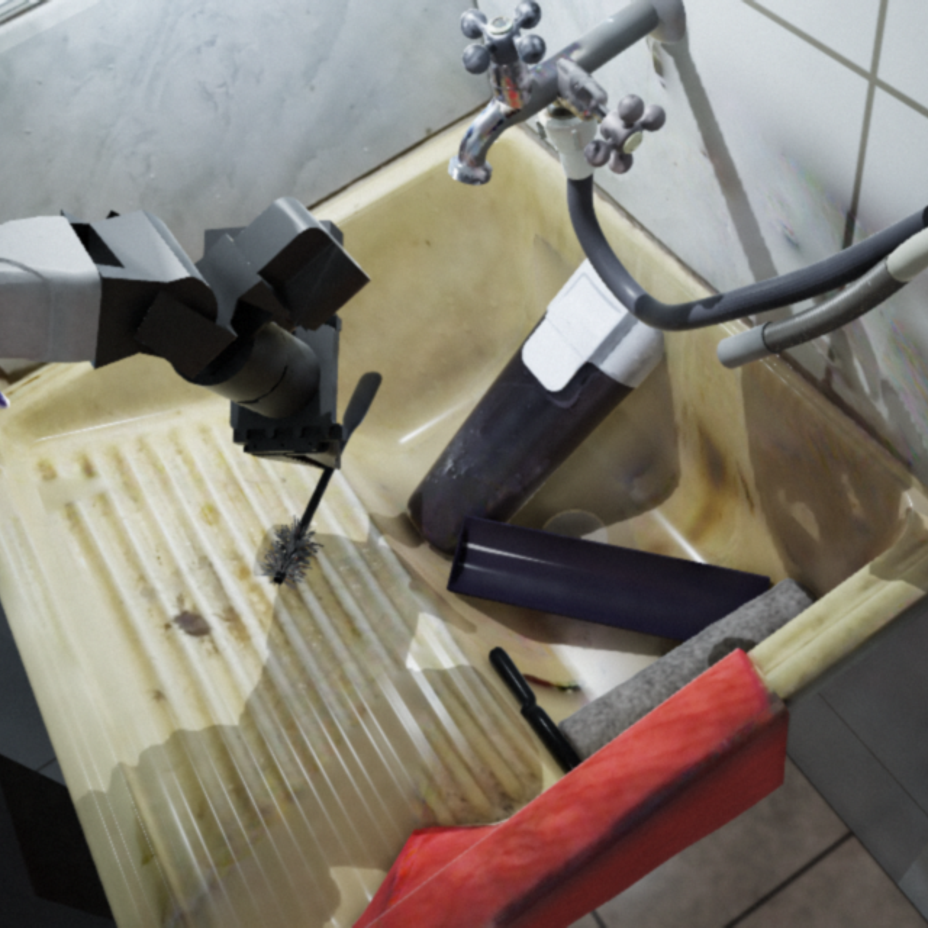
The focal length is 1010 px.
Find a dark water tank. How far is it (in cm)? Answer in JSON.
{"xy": [509, 441], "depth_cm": 93.9}
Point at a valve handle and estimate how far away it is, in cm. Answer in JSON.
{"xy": [619, 142], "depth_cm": 59.0}
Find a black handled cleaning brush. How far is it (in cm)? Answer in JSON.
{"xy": [299, 534], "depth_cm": 71.1}
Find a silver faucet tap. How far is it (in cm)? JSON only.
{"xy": [538, 89], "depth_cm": 59.9}
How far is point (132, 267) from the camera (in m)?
0.52
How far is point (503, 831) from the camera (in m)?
0.61
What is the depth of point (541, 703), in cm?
89.6
